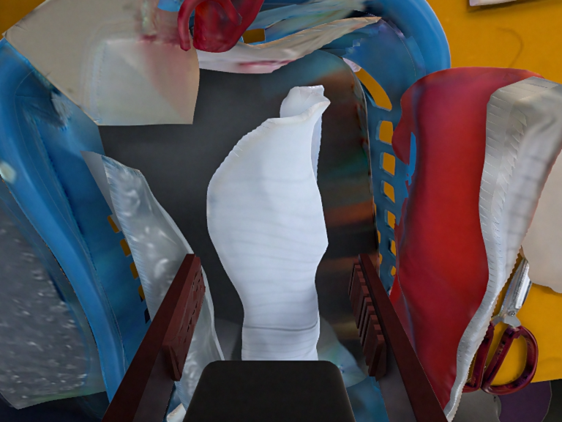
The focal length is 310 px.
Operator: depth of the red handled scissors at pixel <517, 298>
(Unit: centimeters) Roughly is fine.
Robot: The depth is 27 cm.
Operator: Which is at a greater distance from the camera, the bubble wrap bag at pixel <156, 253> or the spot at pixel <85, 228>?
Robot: My answer is the spot at pixel <85, 228>.
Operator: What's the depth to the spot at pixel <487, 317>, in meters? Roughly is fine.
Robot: Around 0.13 m.
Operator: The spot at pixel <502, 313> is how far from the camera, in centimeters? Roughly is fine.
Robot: Maybe 28 cm.
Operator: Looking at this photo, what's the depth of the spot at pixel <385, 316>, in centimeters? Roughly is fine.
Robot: I'd say 10 cm.
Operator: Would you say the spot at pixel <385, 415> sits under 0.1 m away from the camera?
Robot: No
